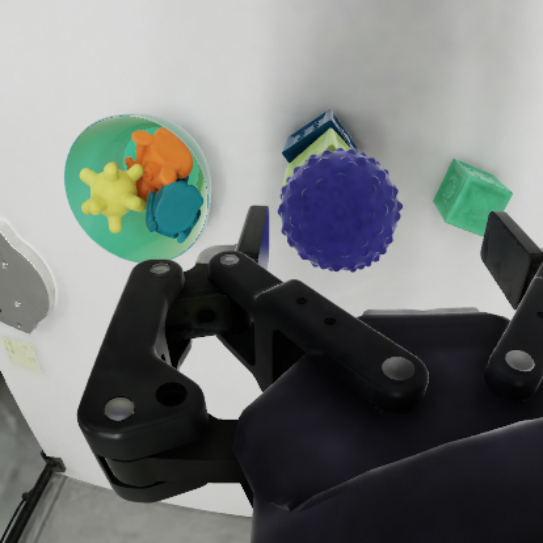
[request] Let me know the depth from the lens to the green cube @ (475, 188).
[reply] 367 mm
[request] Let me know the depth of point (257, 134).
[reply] 415 mm
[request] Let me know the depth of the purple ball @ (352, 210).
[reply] 249 mm
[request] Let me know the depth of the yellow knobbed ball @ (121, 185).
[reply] 382 mm
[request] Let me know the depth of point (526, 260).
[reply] 120 mm
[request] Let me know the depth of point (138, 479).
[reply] 74 mm
